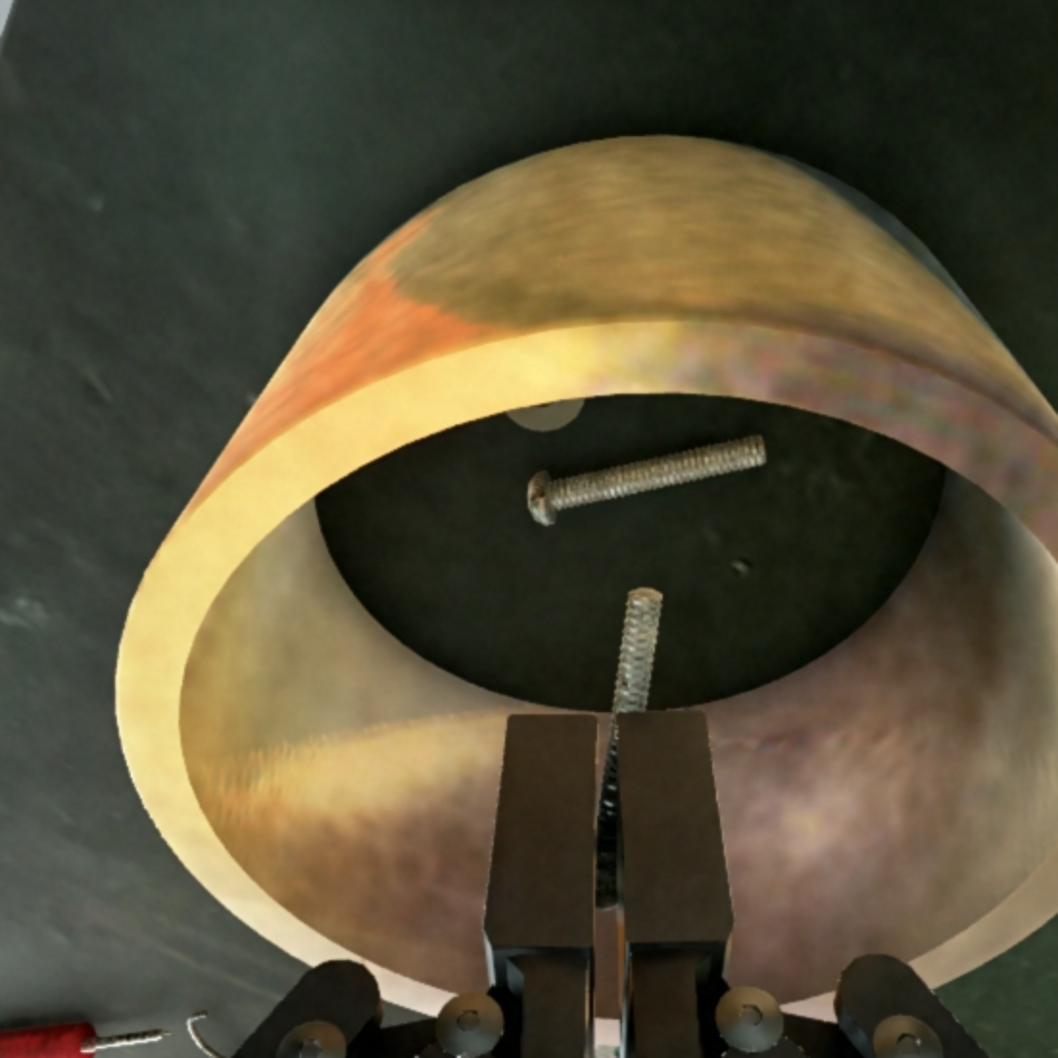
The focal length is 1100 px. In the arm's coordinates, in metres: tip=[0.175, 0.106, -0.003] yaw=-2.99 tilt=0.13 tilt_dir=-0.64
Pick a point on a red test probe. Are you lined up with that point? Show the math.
Red test probe: pixel (60, 1057)
Where the gripper would land: (637, 492)
Offset right in the picture ≈ -0.107 m
Offset up in the picture ≈ -0.127 m
Picture right, in the arm's axes = (cos(yaw), sin(yaw)) = (cos(-2.99), sin(-2.99)) = (-0.989, -0.151)
Picture up, in the arm's axes = (-sin(yaw), cos(yaw)) = (0.151, -0.989)
Move = offset right × picture right + offset up × picture up = -0.107 × (-0.989, -0.151) + (-0.127) × (0.151, -0.989) = (0.087, 0.142) m
Target = tip + move = (0.175, 0.106) + (0.087, 0.142) = (0.262, 0.248) m
Distance to move = √(0.087² + 0.142²) = 0.167 m
Lined up (within 0.02 m)? 0.167 ≥ 0.02, so no
